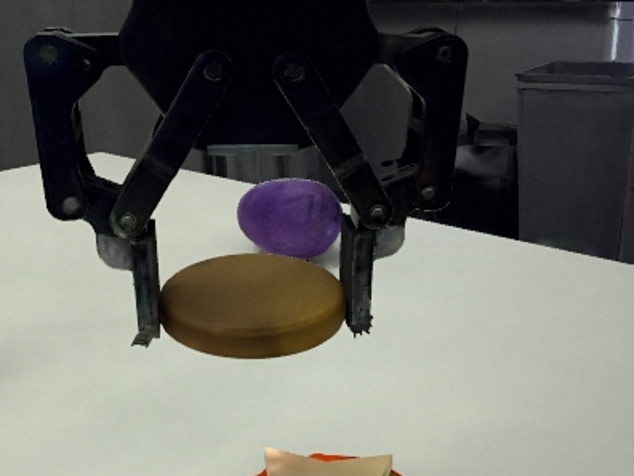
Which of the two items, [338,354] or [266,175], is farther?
[266,175]

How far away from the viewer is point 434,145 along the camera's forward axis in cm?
28.9

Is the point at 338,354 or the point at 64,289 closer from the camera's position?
the point at 338,354

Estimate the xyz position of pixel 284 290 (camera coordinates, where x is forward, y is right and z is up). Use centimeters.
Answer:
(30.9, -1.2, -1.9)

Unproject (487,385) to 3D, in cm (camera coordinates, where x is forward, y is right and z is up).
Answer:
(47.1, 9.6, -8.3)

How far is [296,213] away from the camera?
65.1 cm

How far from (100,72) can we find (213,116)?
0.123 feet

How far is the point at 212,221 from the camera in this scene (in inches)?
31.09

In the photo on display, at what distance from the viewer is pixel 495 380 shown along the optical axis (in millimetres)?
476

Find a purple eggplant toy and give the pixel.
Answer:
(290, 209)

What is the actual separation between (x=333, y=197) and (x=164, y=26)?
40.9cm

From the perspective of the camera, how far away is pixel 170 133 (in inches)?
10.64

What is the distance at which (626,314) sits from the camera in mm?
564

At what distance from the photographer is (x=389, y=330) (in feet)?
1.788

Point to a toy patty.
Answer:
[266, 305]

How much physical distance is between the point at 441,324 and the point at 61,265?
31.4 cm

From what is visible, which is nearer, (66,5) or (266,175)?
(66,5)

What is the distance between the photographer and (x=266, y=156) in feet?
7.018

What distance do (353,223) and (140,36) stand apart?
9.8 centimetres
